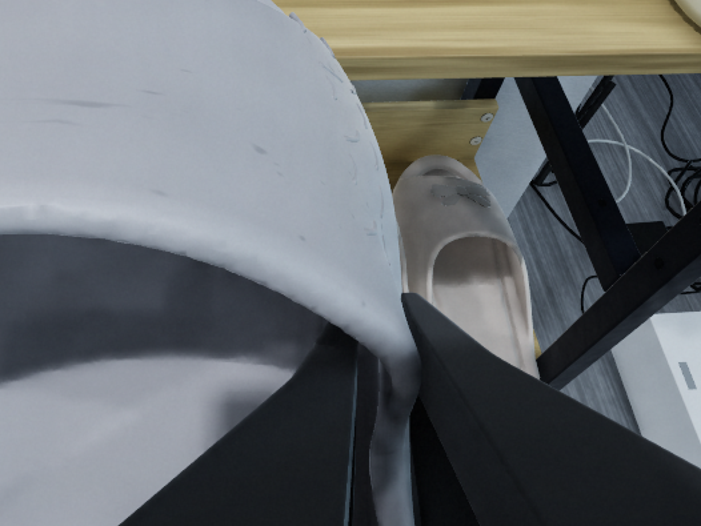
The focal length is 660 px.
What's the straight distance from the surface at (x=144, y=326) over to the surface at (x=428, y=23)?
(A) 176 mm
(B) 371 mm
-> (A) 176 mm
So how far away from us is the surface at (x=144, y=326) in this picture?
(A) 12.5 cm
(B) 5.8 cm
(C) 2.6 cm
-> (A) 12.5 cm
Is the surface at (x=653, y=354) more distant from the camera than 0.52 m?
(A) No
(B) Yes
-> (B) Yes
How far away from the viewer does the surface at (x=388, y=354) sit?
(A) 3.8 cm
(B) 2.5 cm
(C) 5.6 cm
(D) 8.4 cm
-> (D) 8.4 cm
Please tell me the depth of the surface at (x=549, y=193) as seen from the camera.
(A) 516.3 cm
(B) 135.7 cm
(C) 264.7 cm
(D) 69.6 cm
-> (B) 135.7 cm
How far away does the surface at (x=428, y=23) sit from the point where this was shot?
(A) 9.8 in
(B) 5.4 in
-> (A) 9.8 in
